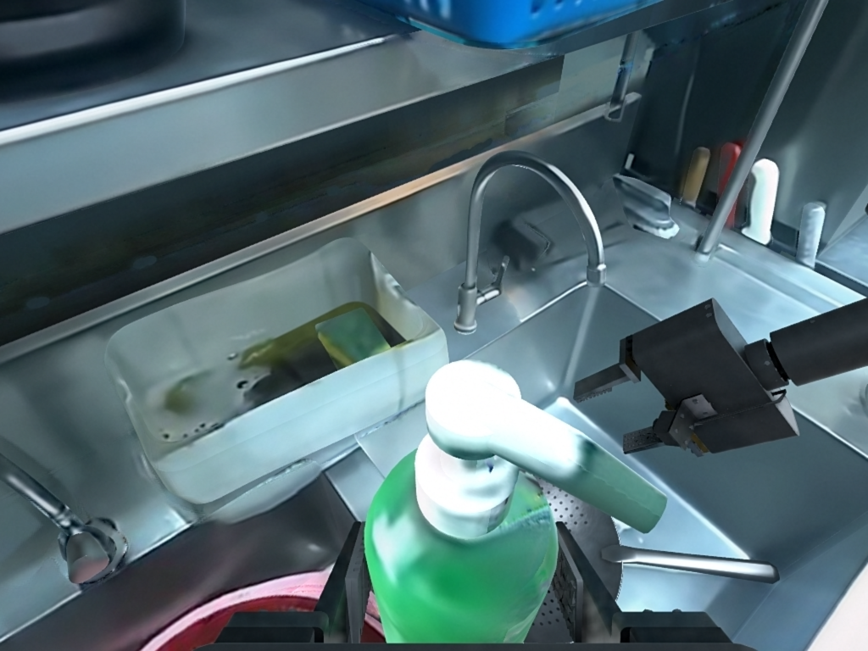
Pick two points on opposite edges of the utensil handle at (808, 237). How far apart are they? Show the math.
Actual size ≈ 8.8 cm
Edges: (796, 262), (823, 210)
Size in pixels = √((823 − 796)² + (262 − 210)²) = 59 px
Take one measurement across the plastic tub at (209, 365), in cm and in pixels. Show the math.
Actual size ≈ 31.6 cm
Edges: (135, 429), (410, 297)
Size in pixels = √((410 − 135)² + (429 − 297)²) = 305 px
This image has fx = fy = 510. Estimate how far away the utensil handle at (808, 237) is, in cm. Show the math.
Distance from the camera = focal length × actual size / size in pixels = 510 × 8.8 / 59 = 76.1 cm
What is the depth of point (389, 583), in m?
0.17
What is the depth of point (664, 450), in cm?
86.9
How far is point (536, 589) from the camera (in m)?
0.17
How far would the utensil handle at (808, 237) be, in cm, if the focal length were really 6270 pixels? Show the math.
Distance from the camera = focal length × actual size / size in pixels = 6270 × 8.8 / 59 = 935.2 cm
